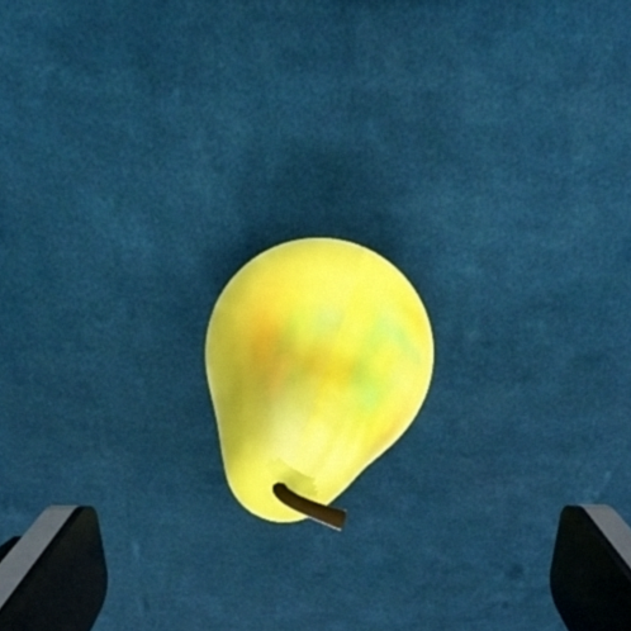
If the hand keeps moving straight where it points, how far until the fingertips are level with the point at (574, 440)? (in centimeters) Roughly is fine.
about 11 centimetres

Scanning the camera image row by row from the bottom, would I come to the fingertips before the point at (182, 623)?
no

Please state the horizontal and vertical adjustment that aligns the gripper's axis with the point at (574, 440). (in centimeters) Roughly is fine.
10 centimetres right, then 4 centimetres down

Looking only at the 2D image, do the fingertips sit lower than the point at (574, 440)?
yes

